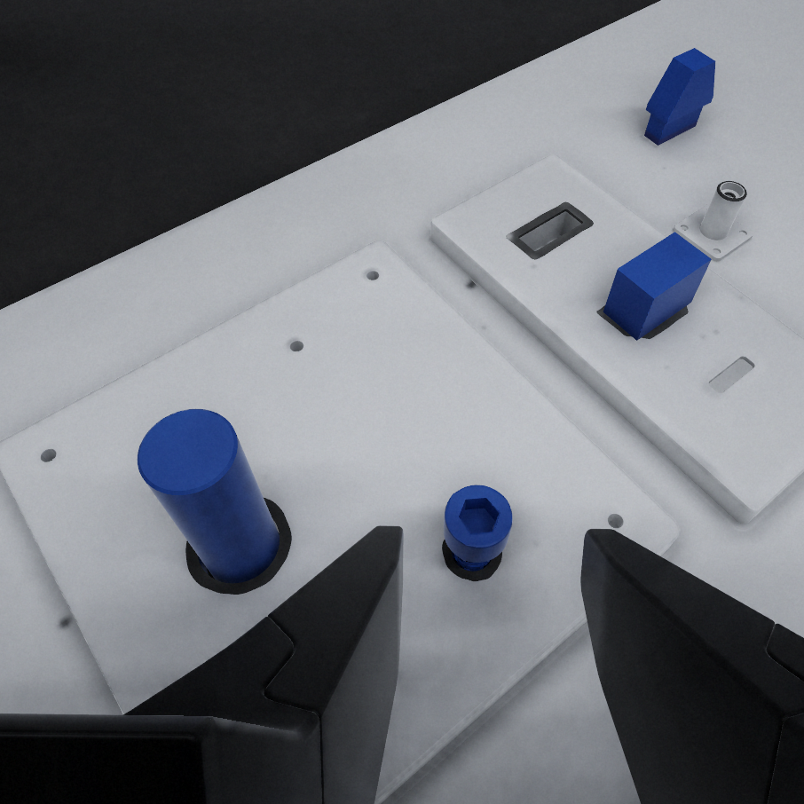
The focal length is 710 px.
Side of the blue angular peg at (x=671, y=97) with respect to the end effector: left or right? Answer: right
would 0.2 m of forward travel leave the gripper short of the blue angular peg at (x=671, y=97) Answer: No.
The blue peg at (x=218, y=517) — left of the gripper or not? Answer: Yes.
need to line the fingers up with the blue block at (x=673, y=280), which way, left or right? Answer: right
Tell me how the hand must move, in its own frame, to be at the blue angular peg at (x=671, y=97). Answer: Right 0.067 m; up 0.080 m; forward 0.146 m.
